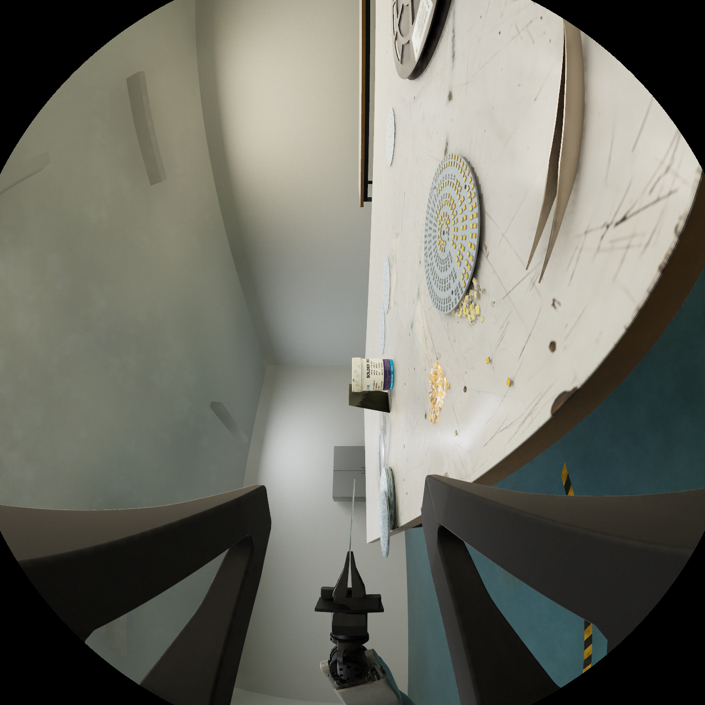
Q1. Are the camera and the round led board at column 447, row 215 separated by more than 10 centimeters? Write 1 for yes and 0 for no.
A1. 1

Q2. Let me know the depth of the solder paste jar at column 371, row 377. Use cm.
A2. It's roughly 46.3 centimeters from the lens.

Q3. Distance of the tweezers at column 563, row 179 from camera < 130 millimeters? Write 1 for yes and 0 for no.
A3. 1

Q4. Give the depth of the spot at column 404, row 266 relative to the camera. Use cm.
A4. Its depth is about 37.3 centimeters.

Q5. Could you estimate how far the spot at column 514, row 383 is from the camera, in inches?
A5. About 4.3 inches.

